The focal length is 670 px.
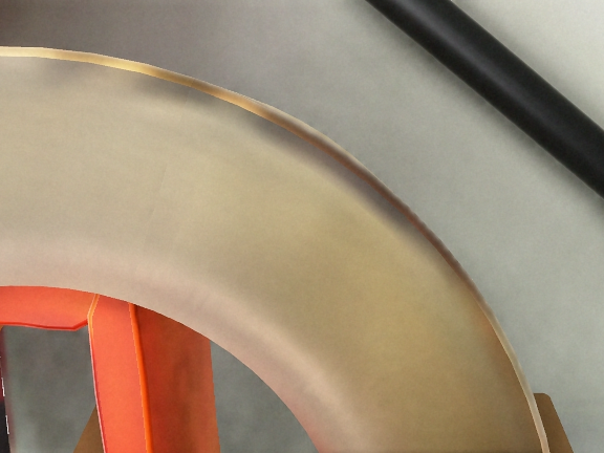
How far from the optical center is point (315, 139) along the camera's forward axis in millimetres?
73

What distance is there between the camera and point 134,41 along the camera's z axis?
0.174 metres

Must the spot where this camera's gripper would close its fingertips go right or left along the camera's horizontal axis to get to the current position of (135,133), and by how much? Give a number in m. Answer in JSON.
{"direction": "left", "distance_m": 0.021}

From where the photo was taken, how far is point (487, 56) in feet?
0.497

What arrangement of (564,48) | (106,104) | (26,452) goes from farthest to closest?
(26,452), (564,48), (106,104)

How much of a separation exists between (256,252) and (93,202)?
0.060 feet

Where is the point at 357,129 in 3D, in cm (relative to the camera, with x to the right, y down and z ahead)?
(1.4, -2.5, 17.4)

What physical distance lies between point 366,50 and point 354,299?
0.364 feet

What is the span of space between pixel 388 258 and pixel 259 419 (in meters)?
0.124

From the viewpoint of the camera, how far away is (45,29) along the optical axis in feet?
0.571

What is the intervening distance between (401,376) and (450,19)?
102mm

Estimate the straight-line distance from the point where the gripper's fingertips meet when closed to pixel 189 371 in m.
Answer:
0.023

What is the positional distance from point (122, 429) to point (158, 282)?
0.072 feet

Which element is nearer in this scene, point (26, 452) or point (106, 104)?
point (106, 104)

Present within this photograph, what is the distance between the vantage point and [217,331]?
7.6 centimetres

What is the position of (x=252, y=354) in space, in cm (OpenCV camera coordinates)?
(-0.6, 1.5, 7.6)

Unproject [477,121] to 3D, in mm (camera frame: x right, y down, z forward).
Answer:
(46, -28, 173)

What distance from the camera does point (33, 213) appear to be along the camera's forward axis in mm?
74

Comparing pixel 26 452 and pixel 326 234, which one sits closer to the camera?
pixel 326 234

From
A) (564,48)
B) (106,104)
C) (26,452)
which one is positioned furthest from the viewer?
(26,452)

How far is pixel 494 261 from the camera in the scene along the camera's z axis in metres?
0.177

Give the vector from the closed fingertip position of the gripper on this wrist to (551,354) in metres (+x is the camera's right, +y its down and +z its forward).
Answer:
(0.064, 0.004, 0.073)

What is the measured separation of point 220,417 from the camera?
186 millimetres

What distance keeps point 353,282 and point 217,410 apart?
12.3cm

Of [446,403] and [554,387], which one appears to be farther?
[554,387]

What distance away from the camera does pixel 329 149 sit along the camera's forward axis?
73 mm

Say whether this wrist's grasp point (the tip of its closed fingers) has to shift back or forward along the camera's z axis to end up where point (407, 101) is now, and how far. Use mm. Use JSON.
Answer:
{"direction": "forward", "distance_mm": 66}
